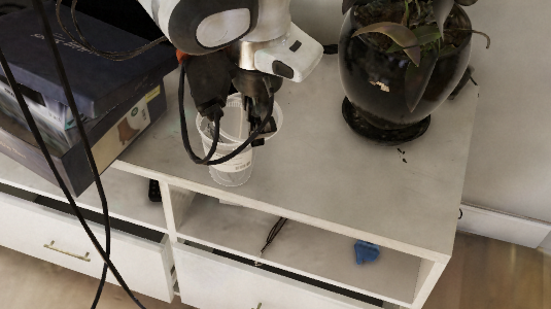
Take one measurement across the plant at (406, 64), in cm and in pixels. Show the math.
True size ≈ 22.2 cm
Endpoints: (338, 64), (467, 64)
Apparent size = 467 - 338 = 129 px
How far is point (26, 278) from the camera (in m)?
1.63
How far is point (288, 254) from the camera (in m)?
1.22
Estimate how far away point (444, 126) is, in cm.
117.1
